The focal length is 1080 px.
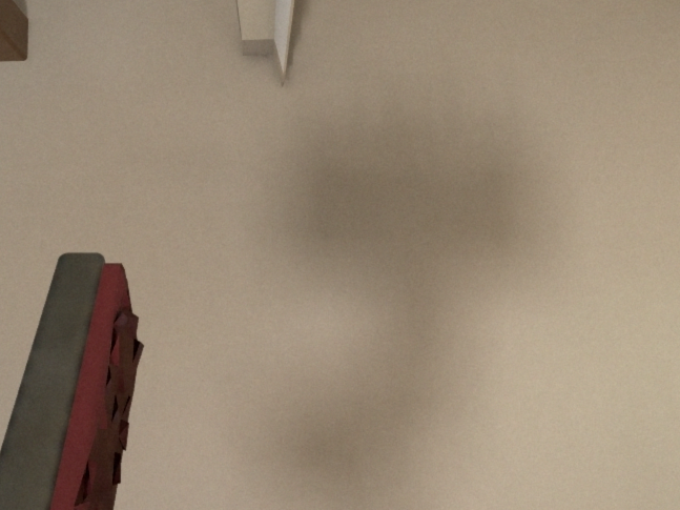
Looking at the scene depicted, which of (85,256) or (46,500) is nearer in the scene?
(46,500)

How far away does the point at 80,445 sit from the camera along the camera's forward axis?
0.358ft

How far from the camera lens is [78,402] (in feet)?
0.37

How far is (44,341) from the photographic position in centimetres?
11.8

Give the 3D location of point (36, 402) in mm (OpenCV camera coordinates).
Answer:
(-31, 15, 112)

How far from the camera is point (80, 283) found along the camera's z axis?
12.4 cm

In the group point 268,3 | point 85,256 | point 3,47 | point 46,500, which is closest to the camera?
point 46,500

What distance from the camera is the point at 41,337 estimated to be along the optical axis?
11.8cm

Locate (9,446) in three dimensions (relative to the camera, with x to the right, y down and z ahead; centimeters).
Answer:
(-3.3, 1.9, 10.8)

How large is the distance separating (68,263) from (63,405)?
0.02 m

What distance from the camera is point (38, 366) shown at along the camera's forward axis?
0.12 m

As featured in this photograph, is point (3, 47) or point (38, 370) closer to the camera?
point (38, 370)

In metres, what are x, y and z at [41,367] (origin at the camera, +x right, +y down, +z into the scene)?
(-0.032, 0.012, 0.115)

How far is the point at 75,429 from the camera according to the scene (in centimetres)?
11.0

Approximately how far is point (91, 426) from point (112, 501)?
14 millimetres

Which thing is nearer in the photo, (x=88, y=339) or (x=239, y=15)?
(x=88, y=339)

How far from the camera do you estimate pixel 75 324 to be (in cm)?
11.9

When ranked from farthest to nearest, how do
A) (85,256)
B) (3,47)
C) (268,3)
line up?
(3,47), (268,3), (85,256)

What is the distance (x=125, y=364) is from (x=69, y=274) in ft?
0.04

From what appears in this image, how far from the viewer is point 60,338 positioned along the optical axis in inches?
4.64

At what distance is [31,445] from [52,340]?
1.4 cm
